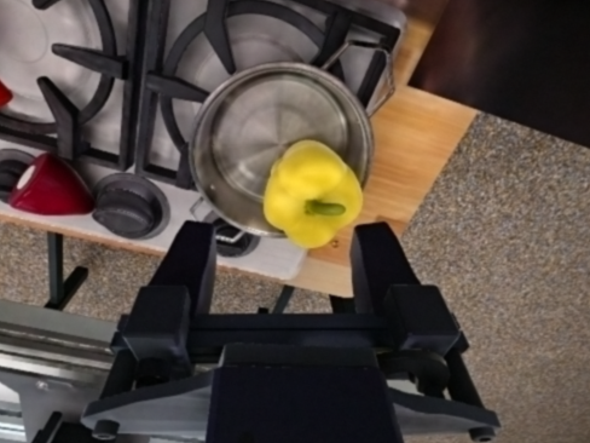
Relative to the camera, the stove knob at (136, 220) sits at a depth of 8.6 inches.
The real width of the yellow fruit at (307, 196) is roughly 1.8 inches.
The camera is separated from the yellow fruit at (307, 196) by 6.0 inches.
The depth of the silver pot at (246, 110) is 7.1 inches.
